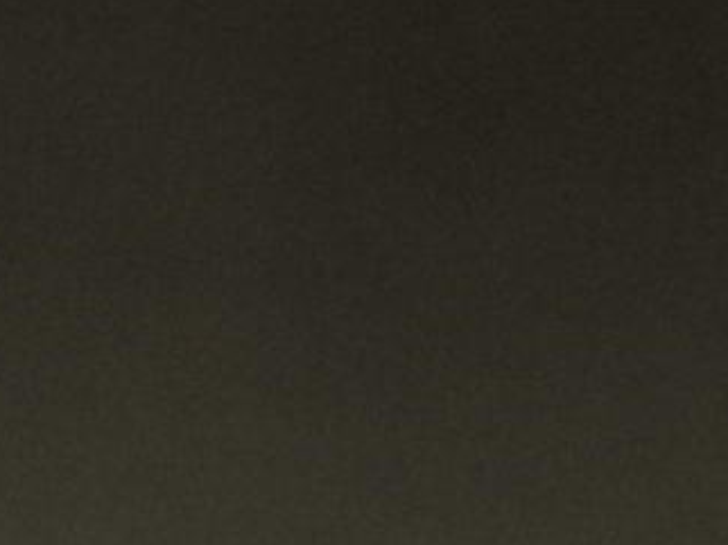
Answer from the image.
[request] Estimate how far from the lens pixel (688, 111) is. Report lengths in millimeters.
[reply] 1013 mm
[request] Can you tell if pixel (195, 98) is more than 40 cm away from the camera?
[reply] yes
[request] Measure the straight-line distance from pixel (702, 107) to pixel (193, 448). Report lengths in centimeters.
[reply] 31 cm
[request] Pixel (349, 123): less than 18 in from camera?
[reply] no
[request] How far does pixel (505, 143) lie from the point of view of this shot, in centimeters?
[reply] 100 cm
